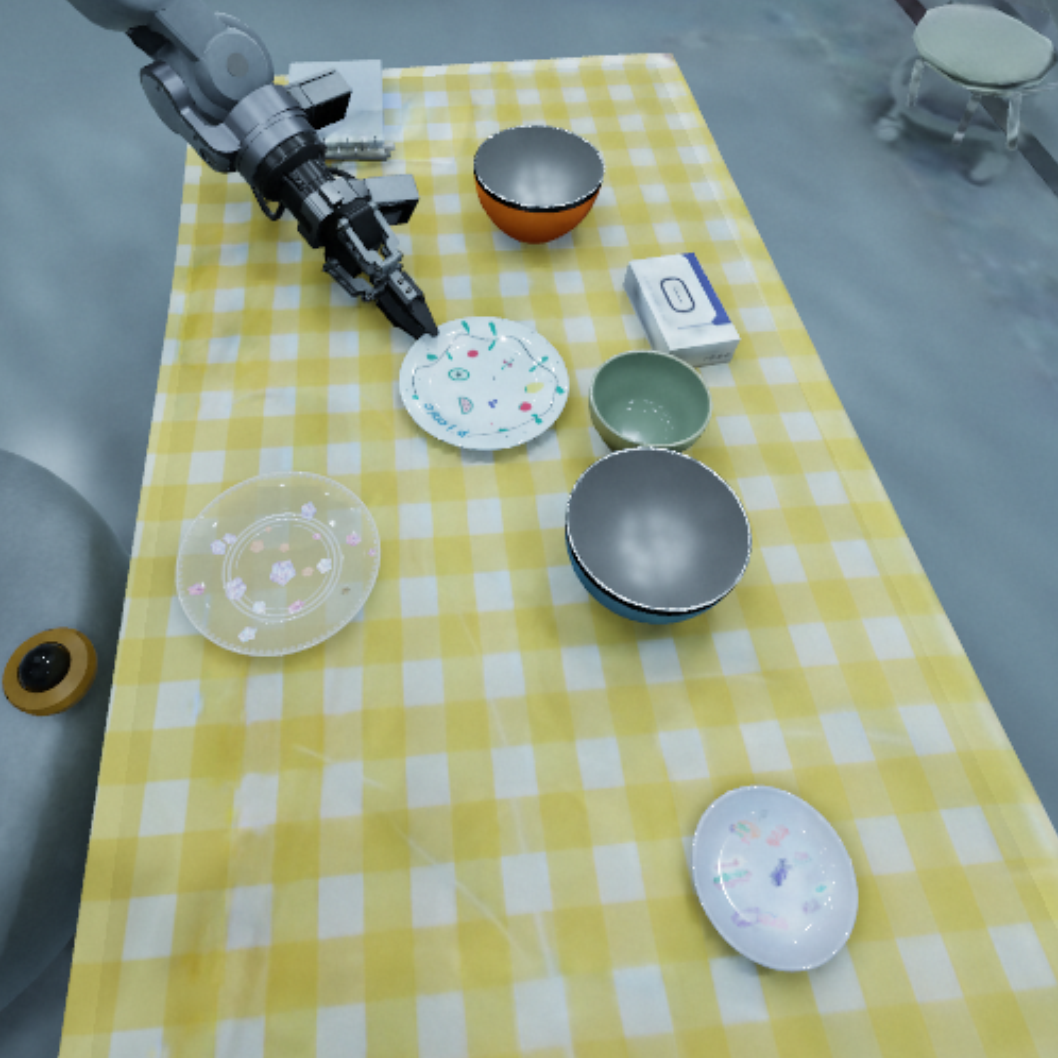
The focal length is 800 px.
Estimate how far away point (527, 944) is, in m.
0.450
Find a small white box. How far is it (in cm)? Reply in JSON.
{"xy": [683, 292], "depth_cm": 70.4}
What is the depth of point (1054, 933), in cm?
45.8
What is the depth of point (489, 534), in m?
0.599
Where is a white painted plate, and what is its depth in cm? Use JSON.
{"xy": [464, 394], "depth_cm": 67.0}
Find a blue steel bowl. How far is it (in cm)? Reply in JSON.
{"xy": [617, 515], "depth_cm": 58.8}
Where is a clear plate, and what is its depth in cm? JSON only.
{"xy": [275, 551], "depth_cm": 58.6}
